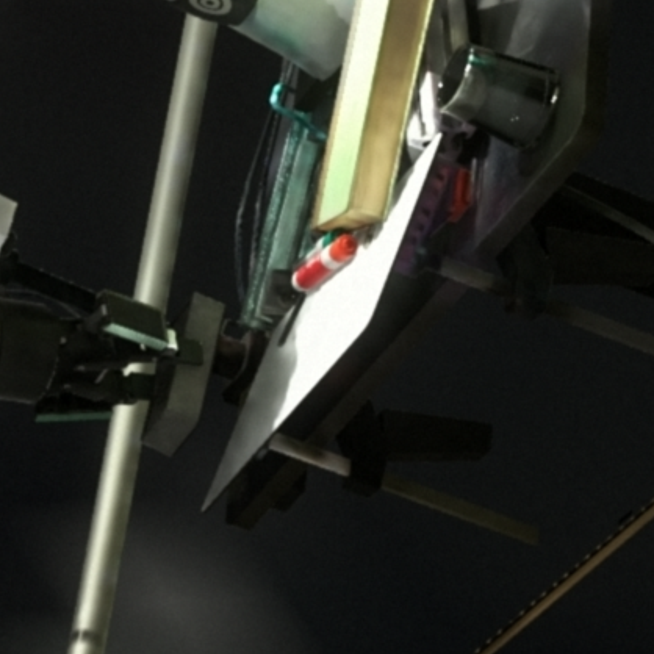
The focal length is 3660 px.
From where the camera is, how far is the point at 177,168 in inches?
149.53

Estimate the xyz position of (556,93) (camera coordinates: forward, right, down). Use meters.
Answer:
(2.621, 0.164, -0.167)

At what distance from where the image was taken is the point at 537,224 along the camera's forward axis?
2.92 m

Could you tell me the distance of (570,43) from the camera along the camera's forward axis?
2.64 metres

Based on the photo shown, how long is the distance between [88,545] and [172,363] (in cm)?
81.4

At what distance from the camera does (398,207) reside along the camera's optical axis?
2724 mm

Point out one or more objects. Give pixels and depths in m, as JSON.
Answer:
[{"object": "red marker", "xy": [321, 266], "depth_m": 2.823}, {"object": "glass", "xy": [501, 97], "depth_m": 2.611}, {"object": "white board", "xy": [346, 304], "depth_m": 2.713}]

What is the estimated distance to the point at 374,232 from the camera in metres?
2.76

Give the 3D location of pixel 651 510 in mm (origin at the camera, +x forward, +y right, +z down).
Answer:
(2420, 214, 121)

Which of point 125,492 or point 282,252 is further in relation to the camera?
point 125,492

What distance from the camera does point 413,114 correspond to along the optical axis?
9.001ft

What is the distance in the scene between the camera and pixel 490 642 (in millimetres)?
2593

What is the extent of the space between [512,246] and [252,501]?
0.38 meters

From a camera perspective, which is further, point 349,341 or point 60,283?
point 60,283

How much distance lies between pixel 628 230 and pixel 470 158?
0.716ft

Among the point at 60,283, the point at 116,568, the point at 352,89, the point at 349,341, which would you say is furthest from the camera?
the point at 116,568

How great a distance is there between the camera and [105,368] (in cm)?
274.6

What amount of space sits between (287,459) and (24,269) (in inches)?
11.16
